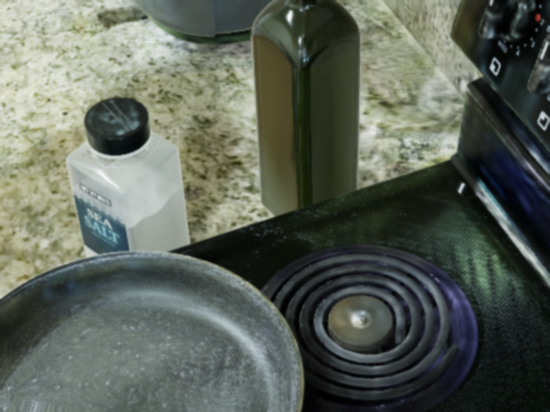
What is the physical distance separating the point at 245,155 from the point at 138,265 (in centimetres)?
26.6

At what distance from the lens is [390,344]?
1.037m

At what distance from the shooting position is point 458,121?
125.9 cm

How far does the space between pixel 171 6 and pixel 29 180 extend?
0.253 meters

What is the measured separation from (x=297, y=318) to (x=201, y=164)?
0.892ft

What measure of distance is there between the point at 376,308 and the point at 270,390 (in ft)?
0.399

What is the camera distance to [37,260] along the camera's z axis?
114.1cm

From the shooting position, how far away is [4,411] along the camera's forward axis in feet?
3.090

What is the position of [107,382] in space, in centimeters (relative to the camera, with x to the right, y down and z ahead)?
(-13.1, 13.9, 95.7)

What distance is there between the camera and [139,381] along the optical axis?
95.7 cm

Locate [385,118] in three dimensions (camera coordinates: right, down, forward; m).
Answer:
(0.114, -0.091, 1.267)

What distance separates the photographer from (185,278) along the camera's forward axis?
1.002 meters

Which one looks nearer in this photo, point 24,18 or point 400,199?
point 400,199

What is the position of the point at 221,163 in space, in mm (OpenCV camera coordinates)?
(-53, -43, 1226)

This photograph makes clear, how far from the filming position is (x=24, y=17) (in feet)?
4.639

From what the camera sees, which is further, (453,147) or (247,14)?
(247,14)

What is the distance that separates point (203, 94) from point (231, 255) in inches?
11.38

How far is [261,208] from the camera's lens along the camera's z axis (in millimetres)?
1179

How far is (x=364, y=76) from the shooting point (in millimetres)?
1316

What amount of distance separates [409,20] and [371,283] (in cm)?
40.4

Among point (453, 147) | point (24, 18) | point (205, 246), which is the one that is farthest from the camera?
point (24, 18)

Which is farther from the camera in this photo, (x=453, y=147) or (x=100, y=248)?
(x=453, y=147)

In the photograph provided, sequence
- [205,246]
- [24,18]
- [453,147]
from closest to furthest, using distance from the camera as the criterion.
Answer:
[205,246]
[453,147]
[24,18]
